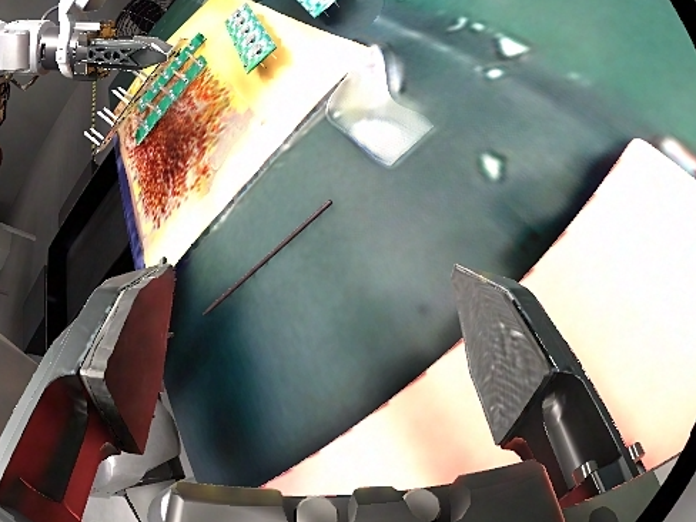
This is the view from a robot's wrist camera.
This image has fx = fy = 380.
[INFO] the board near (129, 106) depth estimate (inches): 12
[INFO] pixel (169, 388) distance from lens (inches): 12
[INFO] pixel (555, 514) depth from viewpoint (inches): 1
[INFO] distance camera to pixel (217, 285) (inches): 12
